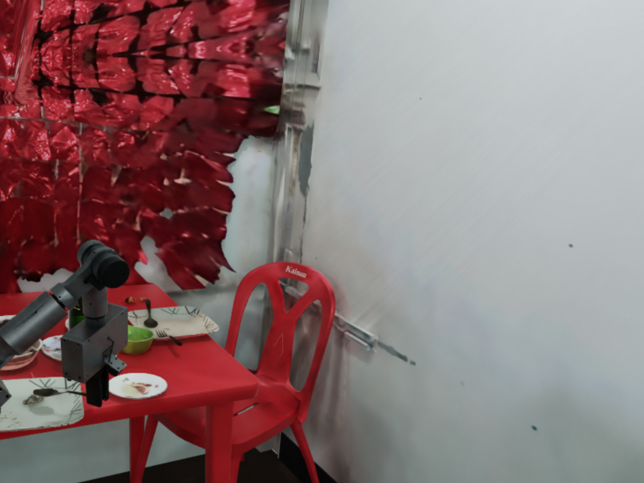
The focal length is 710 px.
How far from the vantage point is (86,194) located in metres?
2.047

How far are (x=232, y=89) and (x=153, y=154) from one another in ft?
1.098

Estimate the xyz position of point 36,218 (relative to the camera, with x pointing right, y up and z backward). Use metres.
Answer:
(-0.805, 0.065, -1.992)

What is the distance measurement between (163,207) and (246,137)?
0.361 m

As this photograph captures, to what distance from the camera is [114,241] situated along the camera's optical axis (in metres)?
2.133

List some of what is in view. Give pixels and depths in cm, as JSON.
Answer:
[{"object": "red chair", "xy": [283, 402], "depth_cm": 217.9}]

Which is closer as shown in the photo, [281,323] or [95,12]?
[95,12]

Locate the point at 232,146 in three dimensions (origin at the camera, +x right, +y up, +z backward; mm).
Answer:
(-289, 307, -2297)

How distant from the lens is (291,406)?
214.6cm

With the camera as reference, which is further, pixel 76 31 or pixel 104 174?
pixel 104 174

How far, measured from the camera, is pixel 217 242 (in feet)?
7.717

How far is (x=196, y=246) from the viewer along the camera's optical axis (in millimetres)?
2307

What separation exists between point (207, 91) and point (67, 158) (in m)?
0.472

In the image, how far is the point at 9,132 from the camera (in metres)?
1.912

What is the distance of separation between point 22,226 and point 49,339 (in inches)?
16.76

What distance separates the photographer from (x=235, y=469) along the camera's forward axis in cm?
192.7

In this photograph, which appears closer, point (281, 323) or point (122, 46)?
point (122, 46)

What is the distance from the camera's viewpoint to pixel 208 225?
2.316 meters
